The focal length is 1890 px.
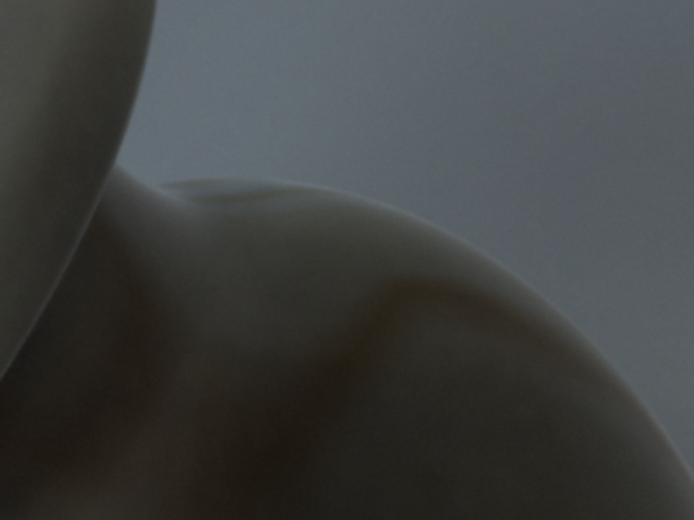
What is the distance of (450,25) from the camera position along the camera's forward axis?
0.389m

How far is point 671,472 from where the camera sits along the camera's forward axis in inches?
5.60

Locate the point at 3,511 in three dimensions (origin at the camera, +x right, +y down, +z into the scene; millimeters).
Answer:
(-19, 14, 105)

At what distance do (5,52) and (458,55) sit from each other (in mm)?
299

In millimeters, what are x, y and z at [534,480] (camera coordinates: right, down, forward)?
(13, 15, 125)

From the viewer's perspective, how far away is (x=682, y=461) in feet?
0.490

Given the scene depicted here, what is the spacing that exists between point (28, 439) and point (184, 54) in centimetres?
33.4

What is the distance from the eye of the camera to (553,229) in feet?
1.123

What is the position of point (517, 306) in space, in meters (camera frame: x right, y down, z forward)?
(0.012, 0.003, 0.138)

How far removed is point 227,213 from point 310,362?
0.016m

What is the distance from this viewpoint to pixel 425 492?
120 mm

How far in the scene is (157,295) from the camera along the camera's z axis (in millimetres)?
115

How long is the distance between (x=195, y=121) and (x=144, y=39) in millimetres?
328

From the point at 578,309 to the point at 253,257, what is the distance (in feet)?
0.676

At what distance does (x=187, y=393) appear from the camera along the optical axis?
0.115 meters

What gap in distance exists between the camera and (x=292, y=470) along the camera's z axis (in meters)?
0.118

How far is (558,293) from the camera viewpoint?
333 millimetres
